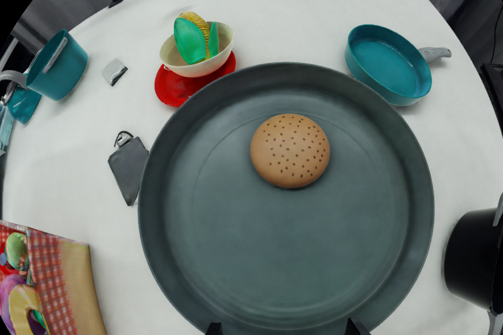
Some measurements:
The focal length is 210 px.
What side-to-side motion aligns the claw with the small teal pan @ (370, 63)? [centimetres] Number only. Count right as positive. -> 11.3
How far are you from the toy burger top bun @ (294, 165)? Measure from the fingertips. [centimetres] Number only. -> 11.7
Could you tell me how far to the left or right the red checkered basket @ (72, 271) is from the fingers? [centimetres] Number only. Positive means right. -> -21.8
Hey, is the surface at (80, 65) within 22 centimetres of your fingertips right now? -> no
Vertical misalignment, gripper frame, to the surface at (486, 131): how much and which way? [centimetres] Number only. Count up as positive. -> 18.2
Aligning with the surface at (473, 149). Lateral correction? Vertical correction? [centimetres] Number only. Positive means right and up. -> 27.4, 14.7
